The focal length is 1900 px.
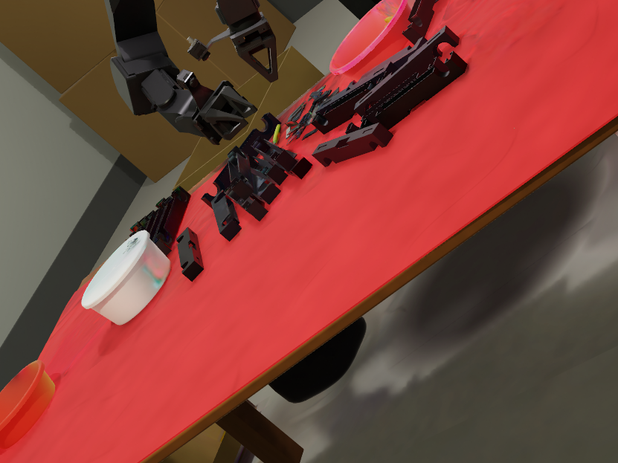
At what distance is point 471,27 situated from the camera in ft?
9.074

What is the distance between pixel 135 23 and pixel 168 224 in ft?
1.865

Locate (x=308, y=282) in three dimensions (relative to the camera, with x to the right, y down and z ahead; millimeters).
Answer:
(-1, 69, 2551)

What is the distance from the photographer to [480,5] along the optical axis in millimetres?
2811

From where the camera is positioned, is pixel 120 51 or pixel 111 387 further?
pixel 120 51

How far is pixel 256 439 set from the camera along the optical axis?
3.539m

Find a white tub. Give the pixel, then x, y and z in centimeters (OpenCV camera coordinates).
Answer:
[126,304], at (-30.0, 12.0, 312.0)

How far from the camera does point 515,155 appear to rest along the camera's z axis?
7.439ft

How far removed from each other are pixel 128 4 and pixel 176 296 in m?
0.834

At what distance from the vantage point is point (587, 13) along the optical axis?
7.911 ft

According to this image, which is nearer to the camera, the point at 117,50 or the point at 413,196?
the point at 413,196

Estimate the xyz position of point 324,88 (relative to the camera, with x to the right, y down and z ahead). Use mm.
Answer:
(26, -242, 3191)

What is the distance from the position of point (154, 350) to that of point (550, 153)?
36.77 inches

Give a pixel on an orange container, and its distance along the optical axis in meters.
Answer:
[18, 413], 3.147 meters

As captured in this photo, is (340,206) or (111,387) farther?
(111,387)

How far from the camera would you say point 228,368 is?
101.05 inches

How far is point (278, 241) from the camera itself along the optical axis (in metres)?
2.790

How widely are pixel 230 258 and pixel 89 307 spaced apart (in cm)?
33.0

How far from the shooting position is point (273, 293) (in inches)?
103.84
